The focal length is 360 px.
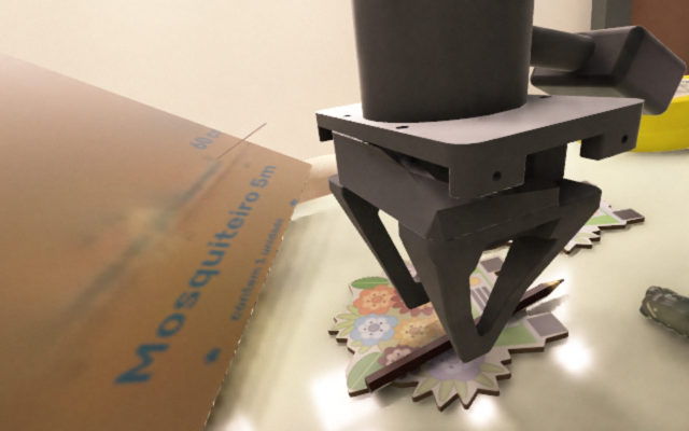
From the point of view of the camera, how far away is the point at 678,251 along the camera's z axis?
205 mm

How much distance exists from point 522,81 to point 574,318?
128 millimetres

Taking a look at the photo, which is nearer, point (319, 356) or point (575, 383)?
point (575, 383)

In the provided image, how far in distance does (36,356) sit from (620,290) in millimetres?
269

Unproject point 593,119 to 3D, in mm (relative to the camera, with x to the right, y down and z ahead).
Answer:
(63, -24, 92)

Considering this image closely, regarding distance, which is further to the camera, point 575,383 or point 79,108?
point 79,108

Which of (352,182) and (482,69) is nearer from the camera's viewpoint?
(482,69)

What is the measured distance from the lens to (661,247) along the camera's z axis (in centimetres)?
21.1

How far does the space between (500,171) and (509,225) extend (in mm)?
26

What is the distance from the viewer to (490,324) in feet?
0.476

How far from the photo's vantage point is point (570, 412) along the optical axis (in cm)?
13.9

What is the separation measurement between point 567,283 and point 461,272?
13.0 cm

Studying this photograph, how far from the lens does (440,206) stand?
3.76 inches

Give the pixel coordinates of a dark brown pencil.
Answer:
(395, 366)

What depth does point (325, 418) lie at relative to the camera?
0.159 metres

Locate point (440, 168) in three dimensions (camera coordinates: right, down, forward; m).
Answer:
(0.045, -0.022, 0.170)

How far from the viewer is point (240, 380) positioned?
0.619 ft

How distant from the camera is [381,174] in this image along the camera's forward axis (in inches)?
4.82
